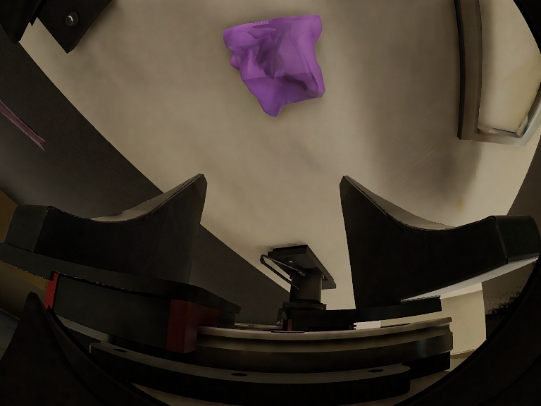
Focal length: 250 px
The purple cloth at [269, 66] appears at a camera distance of 15.4 cm.
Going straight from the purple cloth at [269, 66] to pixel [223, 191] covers 19.7 cm.
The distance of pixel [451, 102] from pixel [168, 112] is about 27.9 cm.
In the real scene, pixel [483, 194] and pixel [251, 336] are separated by 37.6 cm, point to point.
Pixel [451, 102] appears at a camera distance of 17.1 cm.
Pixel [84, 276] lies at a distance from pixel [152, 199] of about 7.5 cm.
